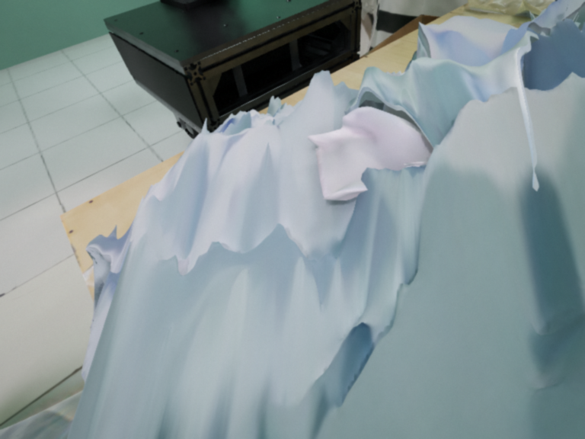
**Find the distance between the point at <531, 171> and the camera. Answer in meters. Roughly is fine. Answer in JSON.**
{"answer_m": 0.12}

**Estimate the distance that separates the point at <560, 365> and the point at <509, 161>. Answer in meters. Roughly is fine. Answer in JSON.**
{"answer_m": 0.08}

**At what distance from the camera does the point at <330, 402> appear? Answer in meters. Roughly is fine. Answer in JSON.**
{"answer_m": 0.12}

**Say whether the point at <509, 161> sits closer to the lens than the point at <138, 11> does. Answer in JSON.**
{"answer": true}

